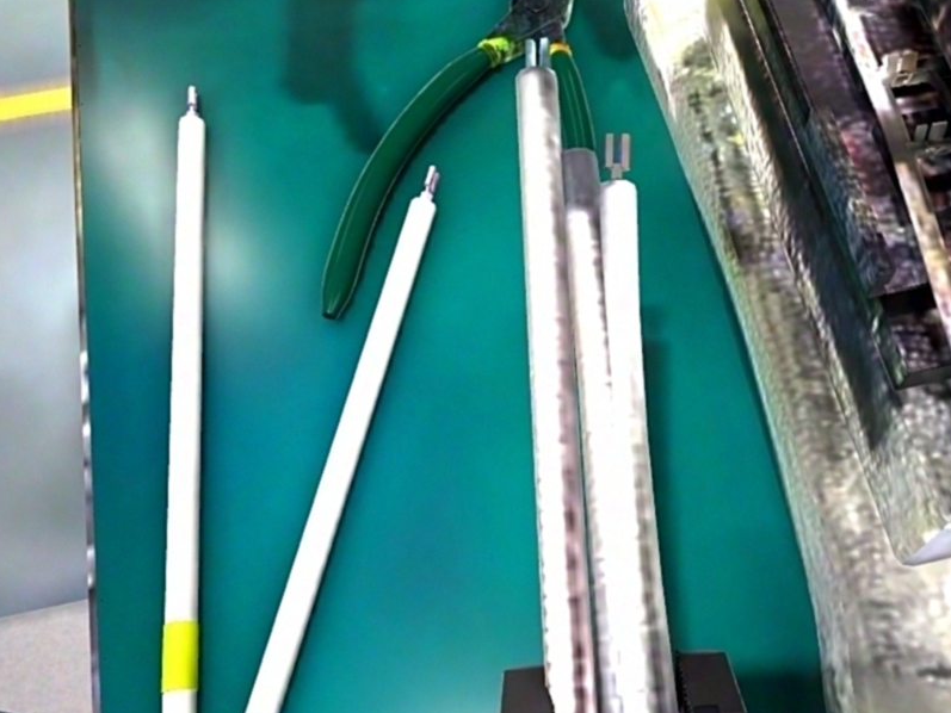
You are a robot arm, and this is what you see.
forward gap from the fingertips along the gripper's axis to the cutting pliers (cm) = 17.2
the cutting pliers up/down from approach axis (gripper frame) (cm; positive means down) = -7.3
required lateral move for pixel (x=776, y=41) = right
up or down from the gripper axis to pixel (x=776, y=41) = up
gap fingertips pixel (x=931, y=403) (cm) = 9.5
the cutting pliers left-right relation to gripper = left
